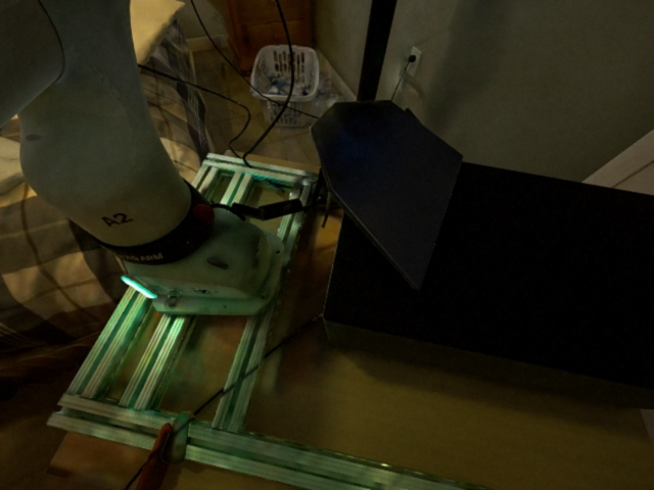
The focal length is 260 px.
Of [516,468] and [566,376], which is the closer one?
[566,376]

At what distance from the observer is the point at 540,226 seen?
1.167 ft

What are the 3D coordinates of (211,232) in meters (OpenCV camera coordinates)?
(-0.146, -0.016, 0.323)

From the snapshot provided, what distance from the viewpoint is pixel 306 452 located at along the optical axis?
0.32m

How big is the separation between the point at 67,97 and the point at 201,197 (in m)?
0.15

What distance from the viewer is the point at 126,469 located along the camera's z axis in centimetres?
33.9

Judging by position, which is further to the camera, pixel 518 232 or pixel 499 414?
pixel 499 414

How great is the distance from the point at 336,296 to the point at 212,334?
256 millimetres

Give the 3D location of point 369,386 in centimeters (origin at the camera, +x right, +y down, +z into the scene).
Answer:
(6.6, 22.0, 39.9)

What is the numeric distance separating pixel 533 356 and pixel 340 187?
276 millimetres

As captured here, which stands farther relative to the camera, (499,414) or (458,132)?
(458,132)

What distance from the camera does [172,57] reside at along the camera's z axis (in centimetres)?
103.0

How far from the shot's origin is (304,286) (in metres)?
0.47

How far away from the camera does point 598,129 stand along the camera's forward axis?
0.73 m

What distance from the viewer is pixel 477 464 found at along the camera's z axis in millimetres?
359

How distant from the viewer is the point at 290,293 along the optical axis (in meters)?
0.46

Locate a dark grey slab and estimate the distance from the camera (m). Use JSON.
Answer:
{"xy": [400, 178], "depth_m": 0.308}

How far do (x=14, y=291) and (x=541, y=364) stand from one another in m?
0.95
